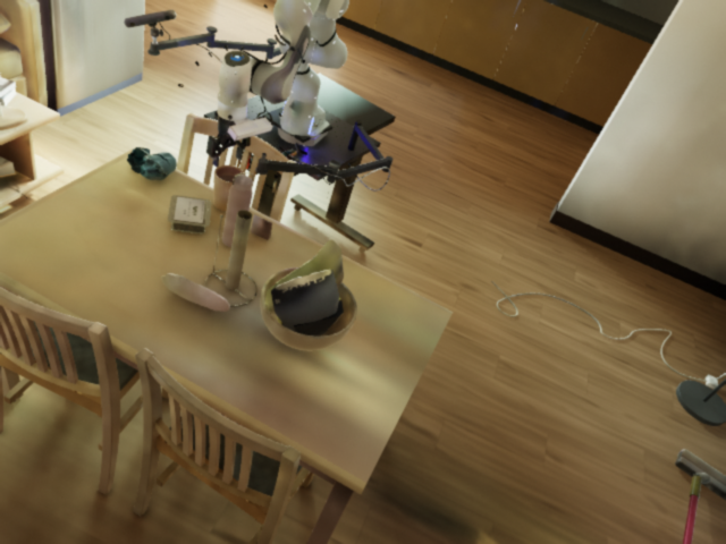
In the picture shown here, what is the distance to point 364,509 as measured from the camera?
223.4 centimetres

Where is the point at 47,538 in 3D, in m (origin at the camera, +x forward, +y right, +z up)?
(1.880, -0.980, -0.829)

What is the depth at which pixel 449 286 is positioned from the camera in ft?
10.915

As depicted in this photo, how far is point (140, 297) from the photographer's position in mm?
1726

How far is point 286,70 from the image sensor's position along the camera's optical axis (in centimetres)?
175.9

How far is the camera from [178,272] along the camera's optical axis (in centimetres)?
183.7

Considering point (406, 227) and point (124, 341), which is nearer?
point (124, 341)

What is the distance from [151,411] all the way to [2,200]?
5.517 ft

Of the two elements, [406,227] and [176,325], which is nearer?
[176,325]

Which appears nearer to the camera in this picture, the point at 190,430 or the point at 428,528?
the point at 190,430

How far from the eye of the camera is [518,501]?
2437mm

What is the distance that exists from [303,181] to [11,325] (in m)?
2.248

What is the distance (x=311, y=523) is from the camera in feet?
7.029

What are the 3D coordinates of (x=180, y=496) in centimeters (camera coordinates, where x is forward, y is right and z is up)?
(208.6, -62.7, -77.5)

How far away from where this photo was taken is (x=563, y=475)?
259.2cm

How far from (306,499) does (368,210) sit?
189.3 centimetres

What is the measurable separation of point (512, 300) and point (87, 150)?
2.495m

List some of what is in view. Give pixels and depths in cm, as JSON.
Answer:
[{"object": "dining chair", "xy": [253, 466], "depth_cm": 177.1}, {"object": "cylinder", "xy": [241, 221], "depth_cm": 166.4}, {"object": "teal cloth", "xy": [153, 167], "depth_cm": 205.8}, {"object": "wooden chair", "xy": [26, 349], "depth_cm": 165.9}]
